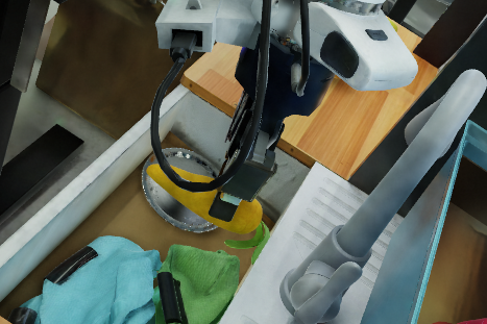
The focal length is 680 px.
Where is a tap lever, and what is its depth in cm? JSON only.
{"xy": [317, 292], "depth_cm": 46.5}
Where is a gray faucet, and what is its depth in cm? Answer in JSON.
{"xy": [443, 114], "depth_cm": 43.1}
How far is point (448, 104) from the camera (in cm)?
43.2
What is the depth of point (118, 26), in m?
1.210
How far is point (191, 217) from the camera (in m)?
0.673
